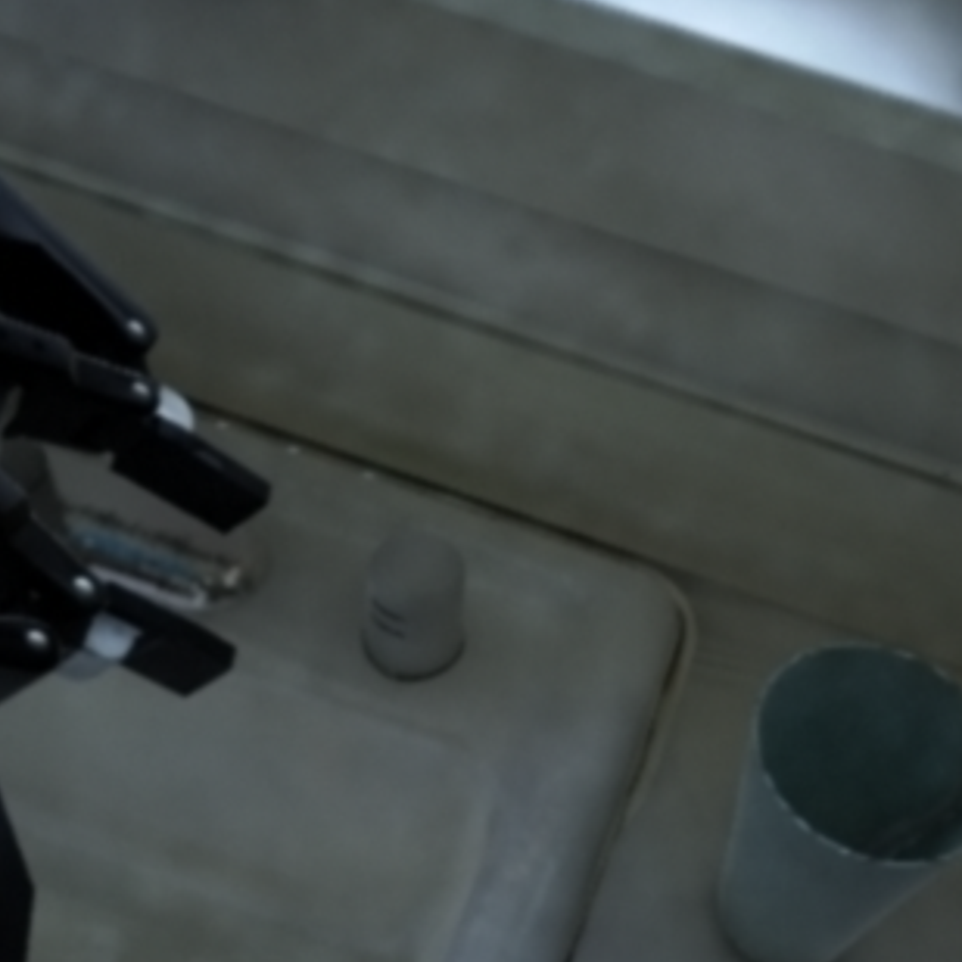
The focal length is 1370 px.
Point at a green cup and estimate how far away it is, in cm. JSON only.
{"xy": [863, 726], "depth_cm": 52.3}
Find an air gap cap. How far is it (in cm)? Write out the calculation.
Position in the image: (412, 624)
Endpoints: (410, 681), (417, 529)
Apparent span = sqrt((417 - 410)^2 + (681 - 529)^2) = 152 px
Real span: about 6.8 cm
Depth = focal length * real span / apparent span = 1370 * 6.8 / 152 = 61.3 cm
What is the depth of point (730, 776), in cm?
60.4
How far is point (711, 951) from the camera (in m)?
0.553
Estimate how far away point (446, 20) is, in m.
0.504
